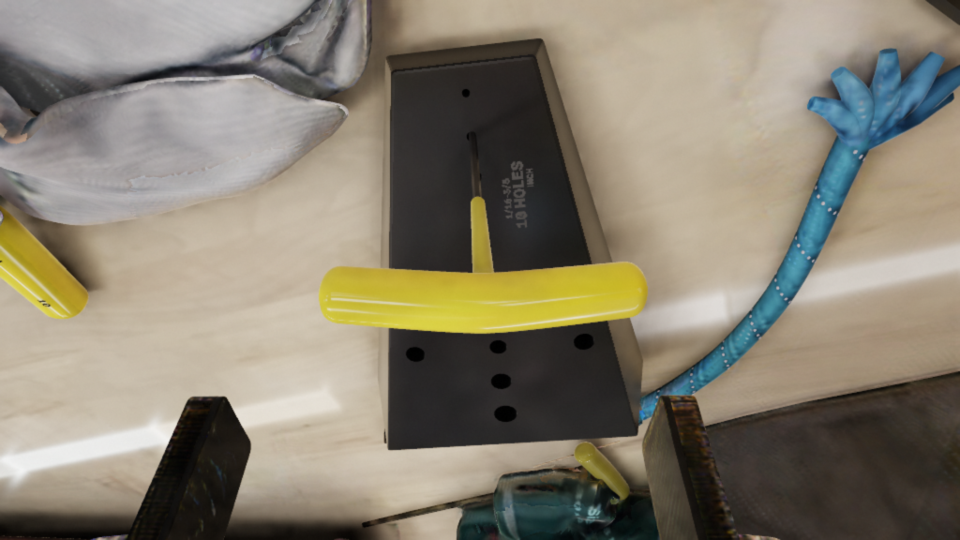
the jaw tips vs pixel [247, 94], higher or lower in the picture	lower
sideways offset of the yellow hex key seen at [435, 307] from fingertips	3 mm to the left
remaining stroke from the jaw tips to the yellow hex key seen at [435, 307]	10 mm
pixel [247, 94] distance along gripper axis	90 mm
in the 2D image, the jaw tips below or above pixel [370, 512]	above
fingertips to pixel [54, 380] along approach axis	122 mm
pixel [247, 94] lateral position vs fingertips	65 mm to the left
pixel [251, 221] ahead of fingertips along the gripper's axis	123 mm
